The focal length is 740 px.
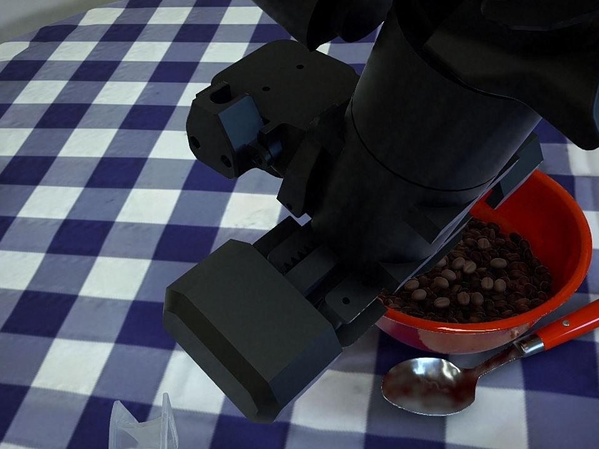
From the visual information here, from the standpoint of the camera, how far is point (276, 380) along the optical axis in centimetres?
25.6

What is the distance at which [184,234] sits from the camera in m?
0.56

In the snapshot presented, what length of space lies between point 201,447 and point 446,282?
18.2cm

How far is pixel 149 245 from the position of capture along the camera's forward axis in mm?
559

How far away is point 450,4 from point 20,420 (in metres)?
0.37

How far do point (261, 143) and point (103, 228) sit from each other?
1.089 feet

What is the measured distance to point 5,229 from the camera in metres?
0.59

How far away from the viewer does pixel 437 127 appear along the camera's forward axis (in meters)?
0.22

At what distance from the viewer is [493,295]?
46.7cm

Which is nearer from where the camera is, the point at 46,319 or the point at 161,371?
the point at 161,371

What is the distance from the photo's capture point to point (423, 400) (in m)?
0.43

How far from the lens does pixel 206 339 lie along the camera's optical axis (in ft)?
0.86

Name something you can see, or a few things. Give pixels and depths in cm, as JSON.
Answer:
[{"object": "spoon", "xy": [437, 376], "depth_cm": 44.4}]

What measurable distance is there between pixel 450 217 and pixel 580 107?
6.7cm

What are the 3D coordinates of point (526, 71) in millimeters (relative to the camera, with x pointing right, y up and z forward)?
(59, 40, 195)

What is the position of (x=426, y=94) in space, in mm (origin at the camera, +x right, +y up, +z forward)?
(36, 37, 210)

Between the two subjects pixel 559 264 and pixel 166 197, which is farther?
pixel 166 197

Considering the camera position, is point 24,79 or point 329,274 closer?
point 329,274
